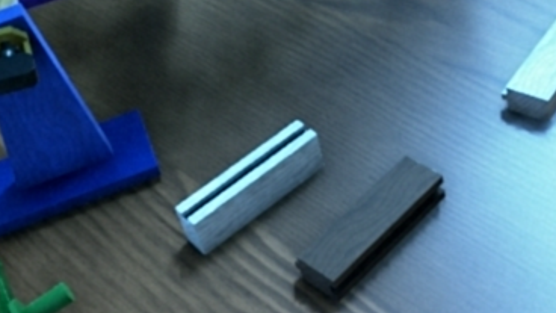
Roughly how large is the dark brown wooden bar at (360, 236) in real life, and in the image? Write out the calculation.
True span ≈ 10.3 cm
Edge pixels: (312, 284), (430, 168)
Span in the image = √((430 - 312)² + (284 - 168)²) = 165 px
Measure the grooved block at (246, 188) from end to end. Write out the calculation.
True span ≈ 10.4 cm
Edge pixels: (186, 234), (317, 136)
Span in the image = √((317 - 186)² + (234 - 136)²) = 164 px
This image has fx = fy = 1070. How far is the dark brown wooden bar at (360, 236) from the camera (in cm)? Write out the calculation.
Distance from the camera = focal length · true span / span in the image = 1070 · 10.3 / 165 = 66.8 cm
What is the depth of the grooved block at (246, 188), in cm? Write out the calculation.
Distance from the camera = focal length · true span / span in the image = 1070 · 10.4 / 164 = 67.9 cm
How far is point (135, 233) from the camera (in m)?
0.694
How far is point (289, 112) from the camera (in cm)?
75.2
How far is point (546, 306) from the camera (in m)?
0.596
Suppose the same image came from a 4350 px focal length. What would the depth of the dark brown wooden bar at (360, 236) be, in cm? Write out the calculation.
Distance from the camera = focal length · true span / span in the image = 4350 · 10.3 / 165 = 271.5 cm
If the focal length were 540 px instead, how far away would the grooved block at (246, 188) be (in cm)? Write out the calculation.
Distance from the camera = focal length · true span / span in the image = 540 · 10.4 / 164 = 34.2 cm
